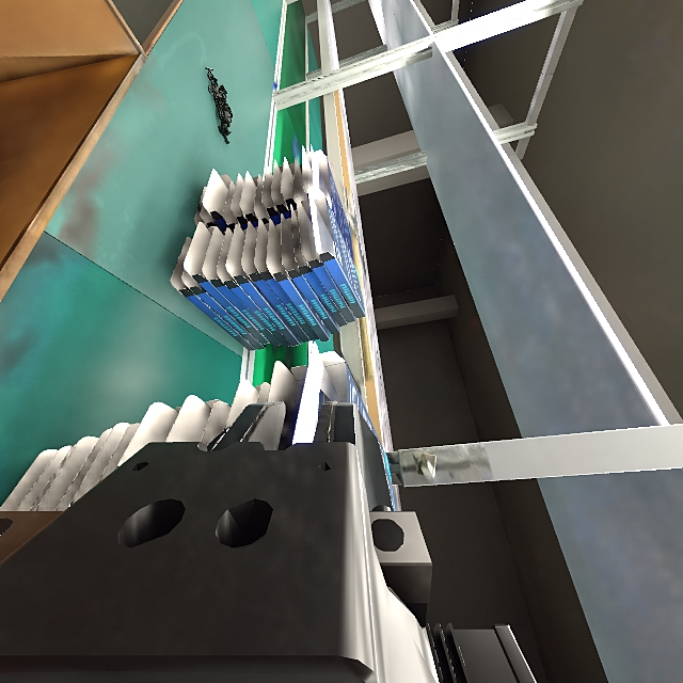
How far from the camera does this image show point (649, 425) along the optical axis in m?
0.307

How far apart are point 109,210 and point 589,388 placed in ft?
2.172

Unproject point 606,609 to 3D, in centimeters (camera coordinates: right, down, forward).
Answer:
(44.6, 45.1, 43.7)

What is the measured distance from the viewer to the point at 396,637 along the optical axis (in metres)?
0.027

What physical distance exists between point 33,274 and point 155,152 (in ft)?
0.801

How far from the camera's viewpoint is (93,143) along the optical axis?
24.4 cm

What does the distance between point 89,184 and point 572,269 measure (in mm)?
618

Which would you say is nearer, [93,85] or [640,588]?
[93,85]

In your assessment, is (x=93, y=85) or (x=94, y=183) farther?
(x=93, y=85)

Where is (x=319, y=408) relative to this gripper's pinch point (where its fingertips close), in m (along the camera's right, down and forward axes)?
(0.002, 0.010, 0.034)

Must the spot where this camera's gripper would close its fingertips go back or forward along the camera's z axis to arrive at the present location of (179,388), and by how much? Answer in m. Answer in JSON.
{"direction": "forward", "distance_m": 0.197}

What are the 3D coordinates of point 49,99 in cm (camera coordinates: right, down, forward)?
(-33.4, -27.7, 29.8)

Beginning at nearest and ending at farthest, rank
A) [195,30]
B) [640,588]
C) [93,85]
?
[93,85] → [640,588] → [195,30]

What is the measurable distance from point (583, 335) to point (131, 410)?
0.590 meters

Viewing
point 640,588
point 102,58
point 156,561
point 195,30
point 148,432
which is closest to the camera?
point 156,561

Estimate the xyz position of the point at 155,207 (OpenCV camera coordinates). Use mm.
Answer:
(-236, -170, 330)

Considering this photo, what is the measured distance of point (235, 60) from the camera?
0.646 meters

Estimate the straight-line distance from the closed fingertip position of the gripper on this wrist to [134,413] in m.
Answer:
0.242

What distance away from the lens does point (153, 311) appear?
0.993 ft

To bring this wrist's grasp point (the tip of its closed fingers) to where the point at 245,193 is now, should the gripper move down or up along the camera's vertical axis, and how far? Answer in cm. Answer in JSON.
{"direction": "up", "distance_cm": 25.9}

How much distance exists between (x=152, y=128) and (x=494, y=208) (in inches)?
25.73

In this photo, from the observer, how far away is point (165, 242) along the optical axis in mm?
338

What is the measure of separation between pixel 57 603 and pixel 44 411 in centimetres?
27.0

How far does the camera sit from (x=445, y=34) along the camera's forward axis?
80.8 centimetres

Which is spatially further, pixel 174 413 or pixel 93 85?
pixel 93 85

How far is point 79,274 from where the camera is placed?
23.4cm

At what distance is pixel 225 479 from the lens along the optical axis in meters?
0.034
